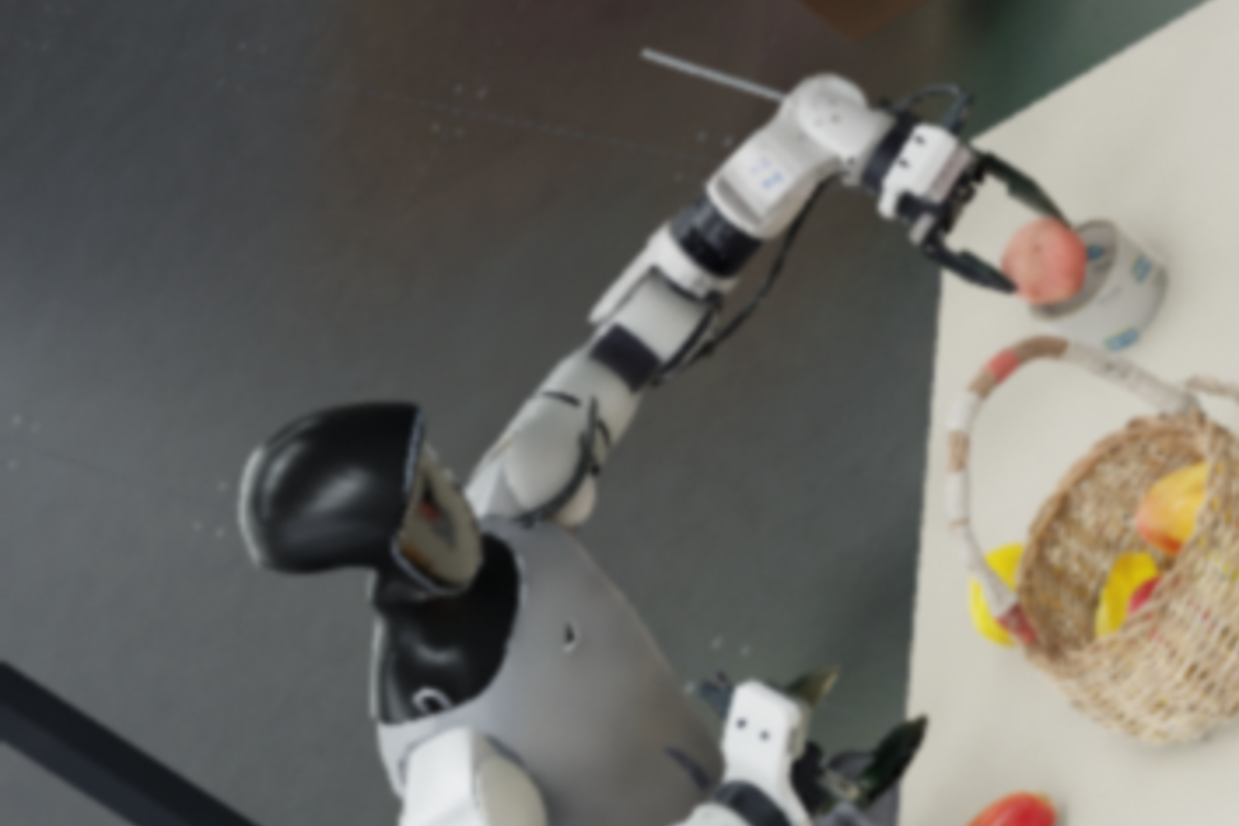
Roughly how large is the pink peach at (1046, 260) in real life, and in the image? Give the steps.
True size ≈ 6.0 cm
Edges: (1001, 260), (1088, 260)
Size in pixels = 1088 − 1001 = 87 px
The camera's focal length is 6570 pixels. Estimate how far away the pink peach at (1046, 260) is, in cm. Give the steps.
Distance from the camera = focal length × true size / size in pixels = 6570 × 6.0 / 87 = 453.1 cm
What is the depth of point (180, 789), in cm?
526.2
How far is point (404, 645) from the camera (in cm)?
431.8
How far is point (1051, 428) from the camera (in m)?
4.538
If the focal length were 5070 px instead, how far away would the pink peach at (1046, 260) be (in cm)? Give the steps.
Distance from the camera = focal length × true size / size in pixels = 5070 × 6.0 / 87 = 349.7 cm
